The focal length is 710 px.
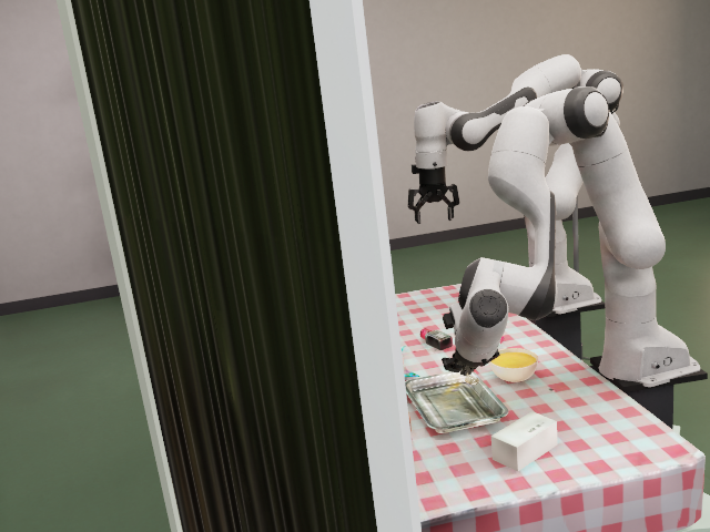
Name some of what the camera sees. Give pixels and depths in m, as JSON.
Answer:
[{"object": "white box", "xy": [527, 435], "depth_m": 1.378}, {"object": "bowl", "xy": [518, 367], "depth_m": 1.695}]

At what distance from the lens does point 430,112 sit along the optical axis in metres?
1.94

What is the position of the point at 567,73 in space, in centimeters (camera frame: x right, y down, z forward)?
(58.1, -52.6, 193.5)

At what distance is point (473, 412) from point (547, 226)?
1.540 feet

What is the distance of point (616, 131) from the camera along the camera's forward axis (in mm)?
1504

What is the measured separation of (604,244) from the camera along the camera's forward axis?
163.4 centimetres

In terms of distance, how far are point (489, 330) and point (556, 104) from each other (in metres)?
0.49

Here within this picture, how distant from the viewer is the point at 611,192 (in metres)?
1.52

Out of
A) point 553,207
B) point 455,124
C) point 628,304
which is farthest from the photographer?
point 455,124

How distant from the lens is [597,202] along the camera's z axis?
5.093ft

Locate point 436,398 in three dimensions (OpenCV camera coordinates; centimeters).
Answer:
(19.3, 31.3, 167.2)

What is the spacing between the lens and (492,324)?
4.236 ft

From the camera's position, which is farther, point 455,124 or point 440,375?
point 455,124

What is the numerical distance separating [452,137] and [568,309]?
62.7cm

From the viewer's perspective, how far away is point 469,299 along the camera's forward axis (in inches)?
51.58

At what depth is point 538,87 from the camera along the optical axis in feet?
6.32

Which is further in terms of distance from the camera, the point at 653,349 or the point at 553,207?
the point at 653,349
